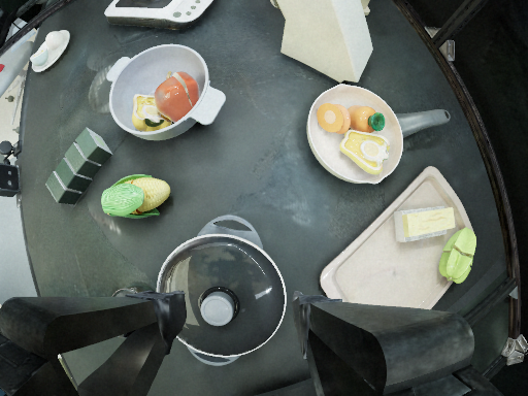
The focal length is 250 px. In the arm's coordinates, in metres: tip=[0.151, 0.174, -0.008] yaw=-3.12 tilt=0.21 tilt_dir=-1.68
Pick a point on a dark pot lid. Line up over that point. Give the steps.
Dark pot lid: pixel (240, 278)
Going straight down, the gripper lands at: (246, 269)
Gap right in the picture: about -0.004 m
Gap up in the picture: about -0.008 m
Picture right, in the arm's axes = (cos(yaw), sin(yaw)) = (cos(-3.12), sin(-3.12)) = (-1.000, -0.022)
Picture up, in the arm's axes = (-sin(yaw), cos(yaw)) = (0.022, -1.000)
Move = gap right * picture right + gap up * picture up = -0.004 * (-1.000, -0.022) + (-0.008) * (0.022, -1.000) = (0.004, 0.008) m
New position = tip + move = (0.151, 0.174) + (0.004, 0.008) = (0.155, 0.182) m
Distance to move = sqrt(0.004^2 + 0.008^2) = 0.009 m
Already lined up (within 0.02 m)? 0.009 < 0.02, so yes
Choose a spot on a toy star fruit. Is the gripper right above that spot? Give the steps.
Toy star fruit: pixel (460, 267)
Going straight down, the gripper lands at: (246, 269)
Gap right in the picture: about 0.255 m
Gap up in the picture: about -0.023 m
Picture right, in the arm's axes = (cos(yaw), sin(yaw)) = (cos(-3.12), sin(-3.12)) = (-1.000, -0.022)
Picture up, in the arm's axes = (-sin(yaw), cos(yaw)) = (0.022, -1.000)
Move = gap right * picture right + gap up * picture up = 0.255 * (-1.000, -0.022) + (-0.023) * (0.022, -1.000) = (-0.256, 0.017) m
New position = tip + move = (0.151, 0.174) + (-0.256, 0.017) = (-0.105, 0.191) m
Distance to move = sqrt((-0.256)^2 + 0.017^2) = 0.257 m
Lined up (within 0.02 m)? 0.257 >= 0.02, so no
